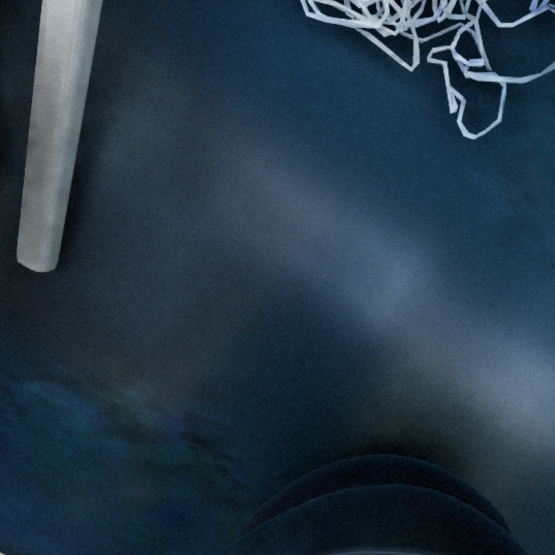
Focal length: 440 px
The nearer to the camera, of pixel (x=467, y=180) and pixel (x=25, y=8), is pixel (x=467, y=180).
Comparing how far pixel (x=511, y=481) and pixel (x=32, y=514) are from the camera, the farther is pixel (x=32, y=514).
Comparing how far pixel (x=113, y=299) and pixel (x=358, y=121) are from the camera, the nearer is pixel (x=358, y=121).
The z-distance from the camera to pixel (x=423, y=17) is 6in.
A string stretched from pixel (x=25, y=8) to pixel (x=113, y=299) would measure 4in.
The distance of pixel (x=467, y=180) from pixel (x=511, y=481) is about 5in.
